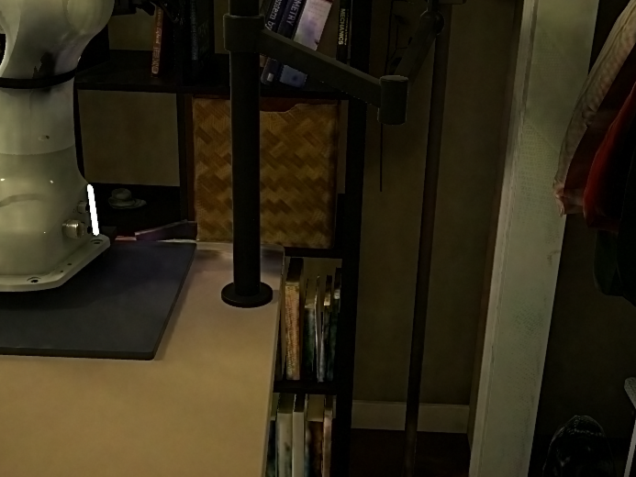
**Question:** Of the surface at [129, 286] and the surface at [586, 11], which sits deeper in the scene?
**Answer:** Between the surface at [586, 11] and the surface at [129, 286], the one that lies farther from the camera is the surface at [586, 11].

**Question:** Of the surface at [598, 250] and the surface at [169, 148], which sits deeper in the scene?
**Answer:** Between the surface at [169, 148] and the surface at [598, 250], the one that lies farther from the camera is the surface at [169, 148].

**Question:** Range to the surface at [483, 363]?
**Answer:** The surface at [483, 363] lies at roughly 6.8 ft from the camera.

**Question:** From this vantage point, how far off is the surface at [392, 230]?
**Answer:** The distance between the lens and the surface at [392, 230] is 7.2 ft.

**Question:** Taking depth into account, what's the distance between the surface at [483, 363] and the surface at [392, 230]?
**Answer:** The surface at [483, 363] and the surface at [392, 230] sit about 1.4 ft from each other.

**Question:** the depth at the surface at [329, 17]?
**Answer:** Looking through the camera, the surface at [329, 17] is about 6.5 ft away.

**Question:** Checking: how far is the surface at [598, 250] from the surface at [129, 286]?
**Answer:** The 3D distance between the surface at [598, 250] and the surface at [129, 286] comes to 3.6 ft.

